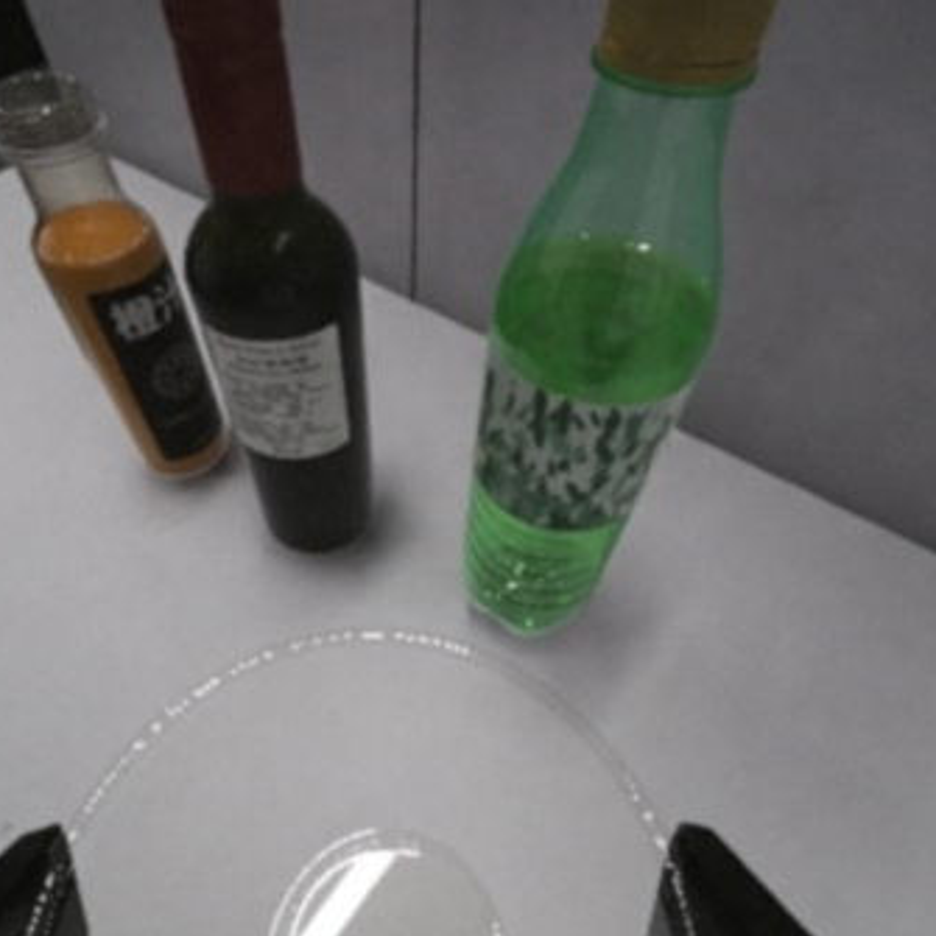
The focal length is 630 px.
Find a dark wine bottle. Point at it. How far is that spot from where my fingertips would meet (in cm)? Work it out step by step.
Where the fingertips would meet: at (368, 873), depth: about 8.0 cm
Dark wine bottle: at (258, 261), depth: about 19.6 cm
Ahead = object depth - fingertip depth = 19.6 - 8.0 = 11.6 cm
Right of the fingertips: about -4.2 cm
Down from the fingertips: about -12.1 cm
Straight-line distance = sqrt(ahead^2 + right^2 + down^2) = sqrt(11.6^2 + (-4.2)^2 + (-12.1)^2) = 17.3 cm
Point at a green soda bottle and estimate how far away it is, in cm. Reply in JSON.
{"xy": [624, 289], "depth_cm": 14.6}
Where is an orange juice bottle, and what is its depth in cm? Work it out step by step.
Position in the image: (93, 289)
Edges: (53, 297), (164, 246)
Apparent span = sqrt((164 - 53)^2 + (297 - 246)^2) = 122 px
Actual span: about 4.9 cm
Depth = focal length * actual span / apparent span = 630 * 4.9 / 122 = 25.3 cm
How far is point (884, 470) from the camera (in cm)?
31.4
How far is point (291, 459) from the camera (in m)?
0.26
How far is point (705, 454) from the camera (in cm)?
36.2
